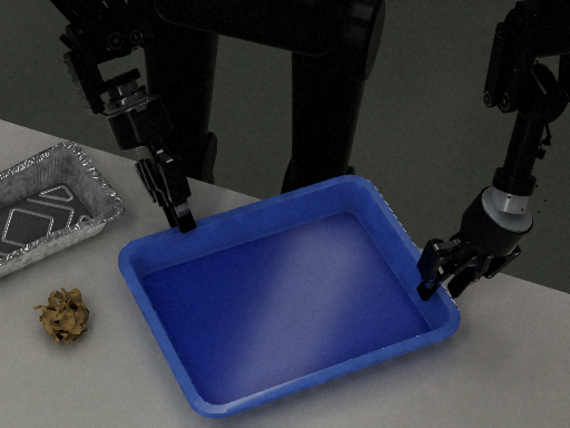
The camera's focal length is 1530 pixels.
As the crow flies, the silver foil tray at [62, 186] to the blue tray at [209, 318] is 30 centimeters.
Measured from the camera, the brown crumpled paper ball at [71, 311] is 187 centimeters away.
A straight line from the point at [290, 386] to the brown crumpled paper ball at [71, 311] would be 29 centimeters long.
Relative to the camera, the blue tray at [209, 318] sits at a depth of 193 centimeters.
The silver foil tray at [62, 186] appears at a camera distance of 207 centimeters.
